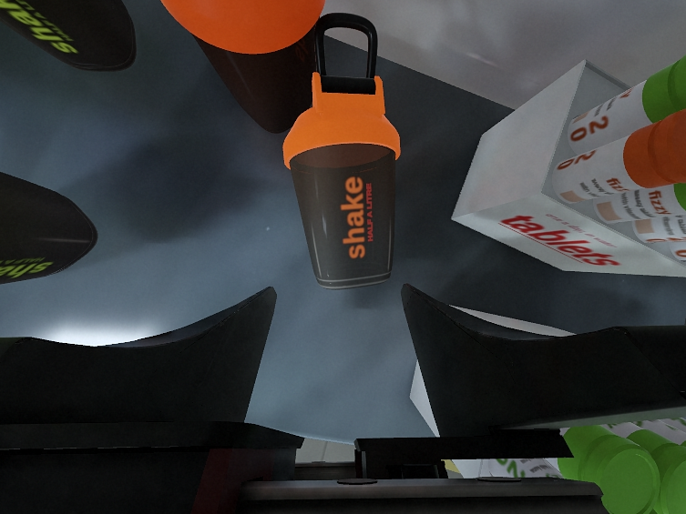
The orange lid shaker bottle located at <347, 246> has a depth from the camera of 144 millimeters.
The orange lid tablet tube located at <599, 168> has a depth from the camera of 116 millimeters.
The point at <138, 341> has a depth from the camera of 68 millimeters.
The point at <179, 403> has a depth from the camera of 69 millimeters.
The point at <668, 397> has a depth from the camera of 29 millimeters.
